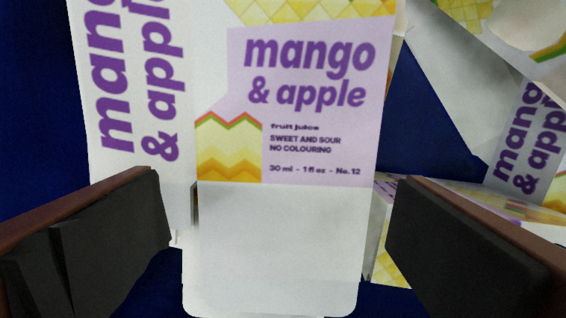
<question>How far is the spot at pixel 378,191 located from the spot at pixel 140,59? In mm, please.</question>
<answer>116 mm</answer>
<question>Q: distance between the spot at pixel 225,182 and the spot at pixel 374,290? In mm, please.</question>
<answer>141 mm</answer>
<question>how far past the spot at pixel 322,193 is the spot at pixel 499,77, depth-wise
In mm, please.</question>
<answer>57 mm</answer>
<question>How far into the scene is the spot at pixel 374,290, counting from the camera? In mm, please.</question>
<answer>150 mm</answer>
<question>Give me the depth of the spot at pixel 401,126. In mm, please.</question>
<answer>149 mm</answer>
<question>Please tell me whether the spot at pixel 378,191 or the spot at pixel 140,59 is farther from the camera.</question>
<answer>The spot at pixel 378,191</answer>
